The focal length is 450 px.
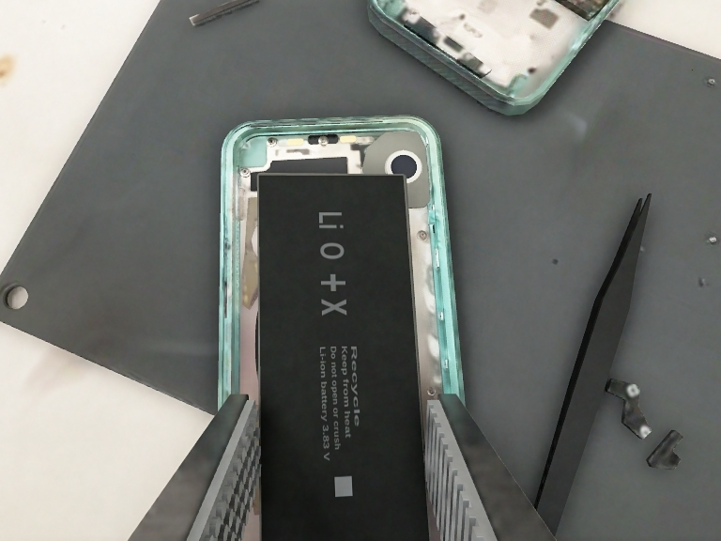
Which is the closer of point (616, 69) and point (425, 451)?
point (425, 451)

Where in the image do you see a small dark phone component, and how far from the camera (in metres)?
(657, 457), 0.142 metres

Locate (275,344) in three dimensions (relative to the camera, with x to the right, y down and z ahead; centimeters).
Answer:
(-2.3, 2.0, 12.2)

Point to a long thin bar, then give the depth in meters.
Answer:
(196, 21), 0.167 meters

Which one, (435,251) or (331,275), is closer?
(331,275)

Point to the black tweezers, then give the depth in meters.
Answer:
[559,484], 0.138 meters

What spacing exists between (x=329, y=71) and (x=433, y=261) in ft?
0.264

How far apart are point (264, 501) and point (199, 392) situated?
4.4 centimetres

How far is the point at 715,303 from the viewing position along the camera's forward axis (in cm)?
15.4

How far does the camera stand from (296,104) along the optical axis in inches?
6.43

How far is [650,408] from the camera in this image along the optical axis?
14.6cm

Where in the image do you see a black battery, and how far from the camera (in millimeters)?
(367, 348), 123 millimeters

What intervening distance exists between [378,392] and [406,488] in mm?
25

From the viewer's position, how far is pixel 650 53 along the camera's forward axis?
173mm

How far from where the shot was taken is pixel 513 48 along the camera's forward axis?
0.168m

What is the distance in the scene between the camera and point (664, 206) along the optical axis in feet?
0.526

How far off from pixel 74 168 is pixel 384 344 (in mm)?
125

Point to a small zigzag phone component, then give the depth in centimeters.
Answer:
(633,424), 14.3 centimeters

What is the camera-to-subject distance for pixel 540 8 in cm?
17.2

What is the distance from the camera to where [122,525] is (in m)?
0.136

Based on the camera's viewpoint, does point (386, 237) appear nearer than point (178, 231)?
Yes

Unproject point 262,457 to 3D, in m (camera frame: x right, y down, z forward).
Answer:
(-0.026, 0.048, 0.116)
